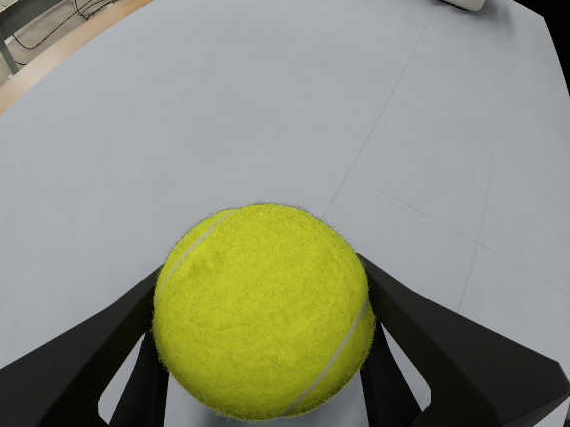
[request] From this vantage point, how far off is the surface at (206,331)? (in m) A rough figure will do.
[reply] 0.07 m
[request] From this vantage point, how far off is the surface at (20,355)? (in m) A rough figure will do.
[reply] 0.13 m
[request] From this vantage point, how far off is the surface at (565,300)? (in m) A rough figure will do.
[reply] 0.16 m
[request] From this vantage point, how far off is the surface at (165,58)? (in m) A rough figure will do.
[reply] 0.25 m
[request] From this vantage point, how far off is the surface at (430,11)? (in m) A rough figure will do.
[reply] 0.33 m
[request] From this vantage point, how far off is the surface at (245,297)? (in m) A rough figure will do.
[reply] 0.07 m
